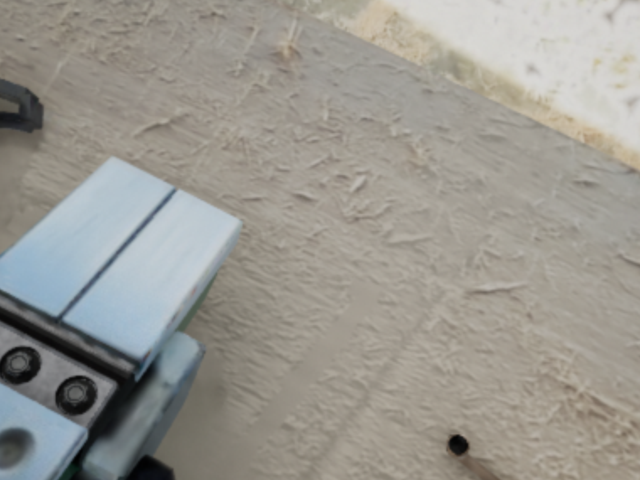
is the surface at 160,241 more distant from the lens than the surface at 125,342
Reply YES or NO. YES
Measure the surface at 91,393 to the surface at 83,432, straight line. 17 mm
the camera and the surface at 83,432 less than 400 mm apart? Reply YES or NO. YES
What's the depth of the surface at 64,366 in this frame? 211 mm
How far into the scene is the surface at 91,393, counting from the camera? 210 mm
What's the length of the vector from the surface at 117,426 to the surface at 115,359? 26 mm
